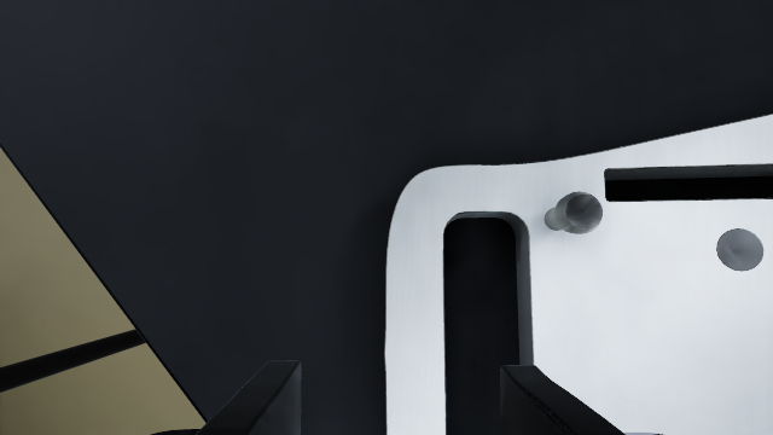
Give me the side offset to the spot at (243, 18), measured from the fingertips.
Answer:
Left: 67 mm.
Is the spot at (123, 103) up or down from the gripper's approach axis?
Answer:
Up.
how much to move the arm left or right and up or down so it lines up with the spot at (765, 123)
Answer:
Right: 117 mm and up: 76 mm.
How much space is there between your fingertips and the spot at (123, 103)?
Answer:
181 mm.
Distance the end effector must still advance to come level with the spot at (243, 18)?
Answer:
73 mm.
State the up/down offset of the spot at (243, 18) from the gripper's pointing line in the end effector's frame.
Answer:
Up: 140 mm.
